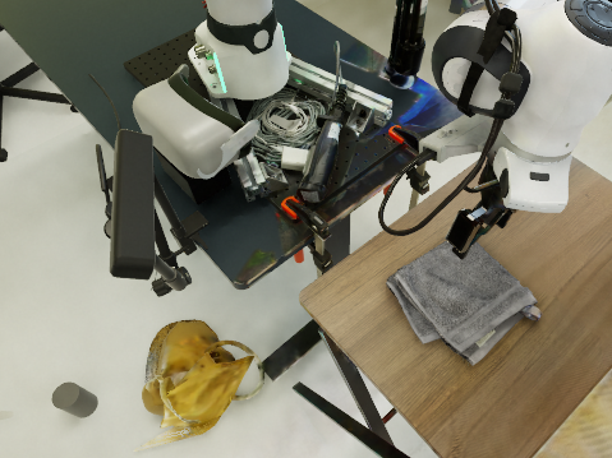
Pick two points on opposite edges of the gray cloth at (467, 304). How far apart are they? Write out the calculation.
Physical size ≈ 18.5 cm
Opposite edges: (429, 250), (495, 344)
Size in pixels = √((495 - 429)² + (344 - 250)²) = 115 px
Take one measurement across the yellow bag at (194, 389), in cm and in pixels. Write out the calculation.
Physical size ≈ 30.5 cm
Opposite edges: (144, 382), (251, 398)
Size in pixels = √((251 - 144)² + (398 - 382)²) = 108 px
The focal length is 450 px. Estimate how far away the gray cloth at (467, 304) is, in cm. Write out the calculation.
Distance from the camera = focal length × physical size / size in pixels = 450 × 18.5 / 115 = 72.4 cm
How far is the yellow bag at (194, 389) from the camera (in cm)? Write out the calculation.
Distance from the camera = focal length × physical size / size in pixels = 450 × 30.5 / 108 = 127.1 cm
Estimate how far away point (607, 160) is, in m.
1.88
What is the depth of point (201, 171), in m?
0.71
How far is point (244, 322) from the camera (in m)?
1.51
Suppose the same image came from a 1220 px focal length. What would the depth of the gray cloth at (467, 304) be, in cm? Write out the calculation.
Distance from the camera = focal length × physical size / size in pixels = 1220 × 18.5 / 115 = 196.3 cm
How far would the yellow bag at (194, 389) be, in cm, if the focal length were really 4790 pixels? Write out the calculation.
Distance from the camera = focal length × physical size / size in pixels = 4790 × 30.5 / 108 = 1352.7 cm
